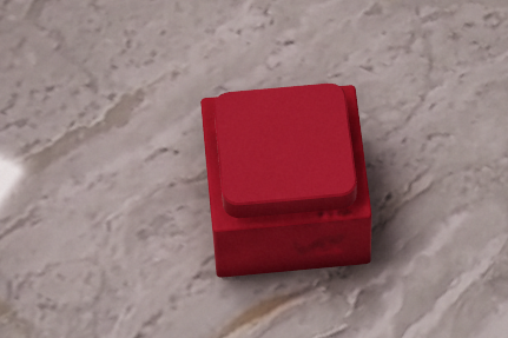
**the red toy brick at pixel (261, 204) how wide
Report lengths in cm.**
The red toy brick at pixel (261, 204) has a width of 3.2 centimetres.

